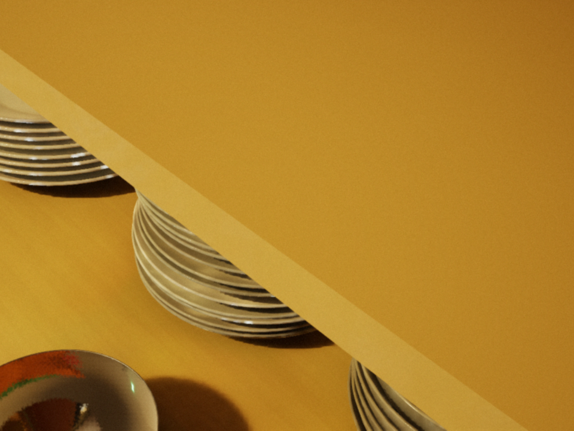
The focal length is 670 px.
Pixel <241, 140> is how far from the camera?
about 23.0 cm
farther from camera: pixel <0, 316> or pixel <447, 140>?
pixel <0, 316>
Please report the distance between the lens and pixel <52, 315>.
about 51.4 cm
So which is further, pixel <216, 58> or pixel <191, 328>?
pixel <191, 328>
What's the depth of pixel <366, 428> in this frame?
about 37.0 cm
How much distance lies between pixel <191, 328> and pixel <52, 315>, point to point?
about 10.5 cm
If you measured straight from pixel <216, 58> to pixel <0, 316> with a ruler, what would you get?
about 32.9 cm
